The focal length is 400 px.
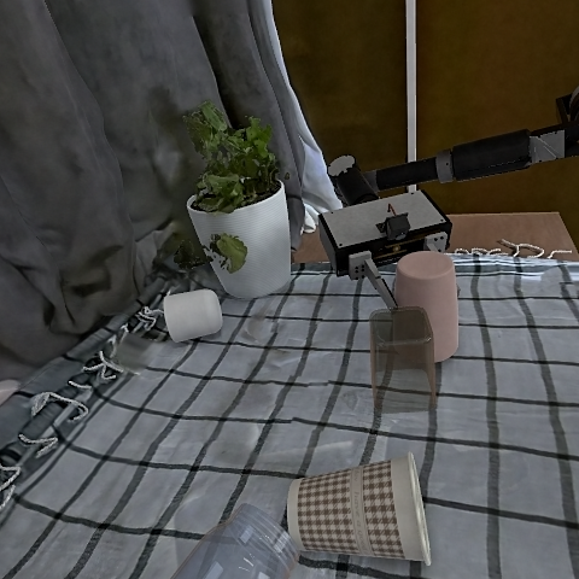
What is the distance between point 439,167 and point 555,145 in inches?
5.75

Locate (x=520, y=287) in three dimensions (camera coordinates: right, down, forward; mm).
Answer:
(320, -2, 538)

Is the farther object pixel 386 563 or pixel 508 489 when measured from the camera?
pixel 508 489

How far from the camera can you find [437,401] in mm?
407

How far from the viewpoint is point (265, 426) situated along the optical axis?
421mm

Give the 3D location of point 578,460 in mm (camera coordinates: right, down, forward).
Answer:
(247, 146, 326)

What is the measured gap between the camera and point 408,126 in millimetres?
726

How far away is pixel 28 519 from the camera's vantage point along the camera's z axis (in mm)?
380

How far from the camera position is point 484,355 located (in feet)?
1.47

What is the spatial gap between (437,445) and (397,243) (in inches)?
9.28

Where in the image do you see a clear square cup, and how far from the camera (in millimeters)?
(404,381), 379 millimeters

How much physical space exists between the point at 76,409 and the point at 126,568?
21.2 cm

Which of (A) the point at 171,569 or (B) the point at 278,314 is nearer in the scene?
(A) the point at 171,569

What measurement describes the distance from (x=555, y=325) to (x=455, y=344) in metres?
0.14

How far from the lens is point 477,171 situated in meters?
0.56

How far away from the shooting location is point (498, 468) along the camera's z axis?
33.5cm

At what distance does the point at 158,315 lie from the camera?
625 millimetres

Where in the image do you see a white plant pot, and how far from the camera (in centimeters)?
[257, 257], 58.8 centimeters

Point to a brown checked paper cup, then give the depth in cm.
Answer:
(379, 501), 26.8 cm

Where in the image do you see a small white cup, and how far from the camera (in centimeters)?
[182,314], 53.8 centimeters

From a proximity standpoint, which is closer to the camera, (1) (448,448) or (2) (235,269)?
(1) (448,448)
